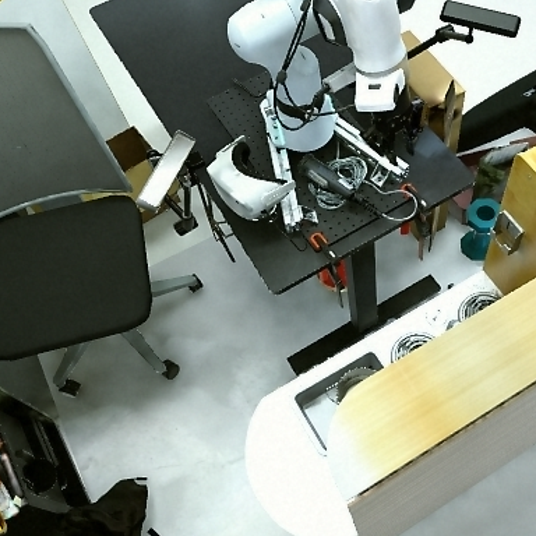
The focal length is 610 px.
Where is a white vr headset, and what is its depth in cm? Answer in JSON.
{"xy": [243, 198], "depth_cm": 137.2}
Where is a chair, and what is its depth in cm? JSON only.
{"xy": [17, 115], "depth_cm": 160.3}
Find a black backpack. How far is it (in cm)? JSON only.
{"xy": [98, 518], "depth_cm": 164.4}
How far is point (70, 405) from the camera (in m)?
2.07
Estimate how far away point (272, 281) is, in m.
1.44
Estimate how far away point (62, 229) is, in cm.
181.0
